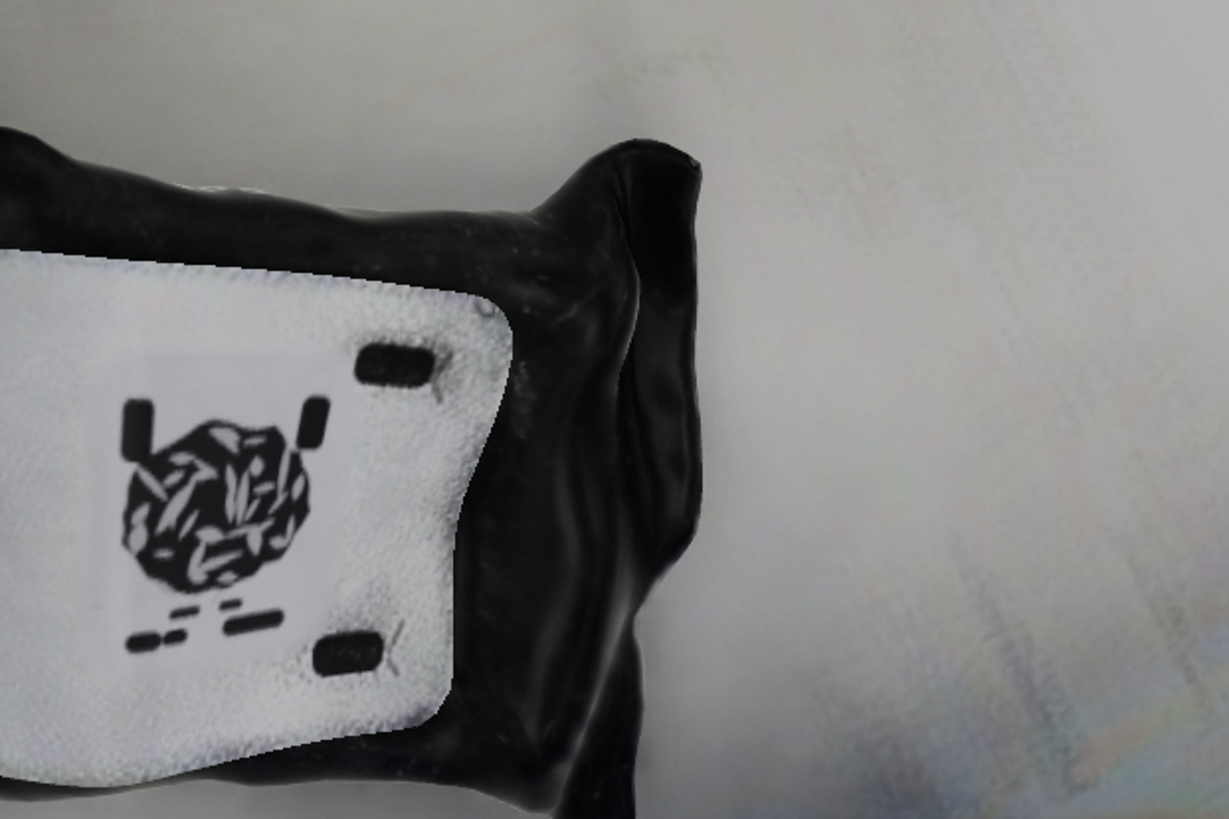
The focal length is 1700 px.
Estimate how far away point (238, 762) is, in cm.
19.0
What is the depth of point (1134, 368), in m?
0.259
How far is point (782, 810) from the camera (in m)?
0.243
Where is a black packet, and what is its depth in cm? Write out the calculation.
Location: (349, 519)
Edges: (115, 795), (140, 172)
Apparent span = sqrt((140 - 115)^2 + (795 - 172)^2) = 624 px
Actual span ≈ 6.5 cm
Distance = focal length * actual span / apparent span = 1700 * 6.5 / 624 = 17.7 cm
